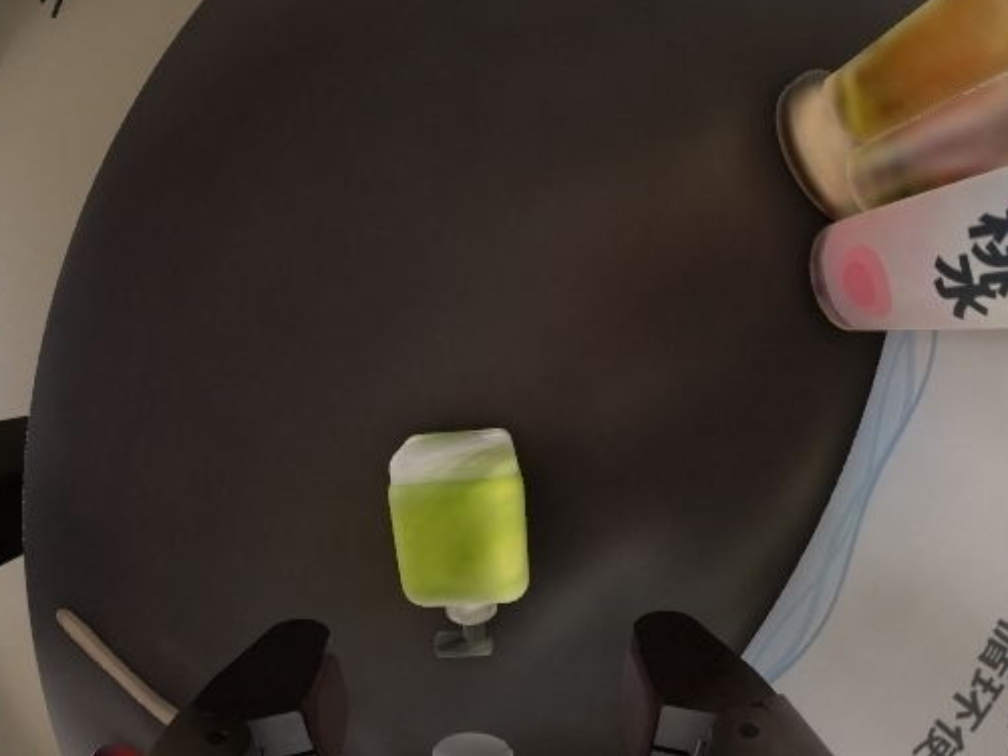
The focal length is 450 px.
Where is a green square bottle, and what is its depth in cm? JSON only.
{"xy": [455, 503], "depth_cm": 16.4}
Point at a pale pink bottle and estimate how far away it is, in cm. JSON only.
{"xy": [964, 254], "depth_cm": 9.8}
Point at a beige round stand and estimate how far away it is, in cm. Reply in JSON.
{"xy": [797, 131], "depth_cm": 18.8}
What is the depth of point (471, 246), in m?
0.210
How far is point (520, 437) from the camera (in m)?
0.216
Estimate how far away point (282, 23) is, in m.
0.201
